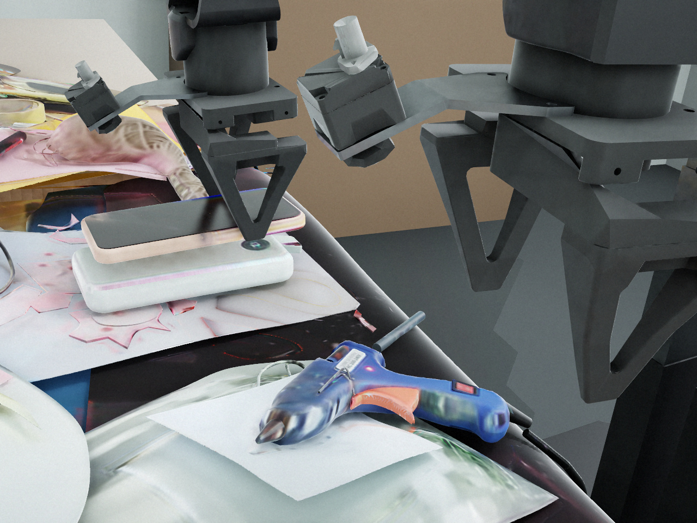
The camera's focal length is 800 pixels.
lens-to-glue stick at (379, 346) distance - 51.9 centimeters.
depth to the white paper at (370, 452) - 38.8 centimeters.
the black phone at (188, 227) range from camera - 55.7 centimeters.
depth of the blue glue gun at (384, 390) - 43.3 centimeters.
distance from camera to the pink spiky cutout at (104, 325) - 53.1 centimeters.
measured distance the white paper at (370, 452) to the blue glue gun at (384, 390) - 5.1 centimeters.
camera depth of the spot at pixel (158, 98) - 51.5 centimeters.
